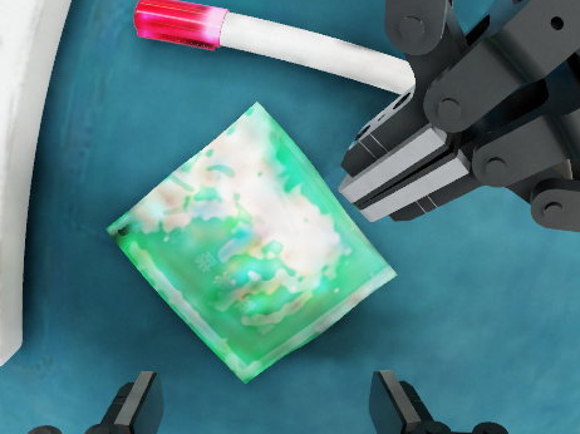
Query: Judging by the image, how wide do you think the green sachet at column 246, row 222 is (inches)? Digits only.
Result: 3.5
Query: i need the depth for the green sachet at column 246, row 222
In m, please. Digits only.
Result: 0.160
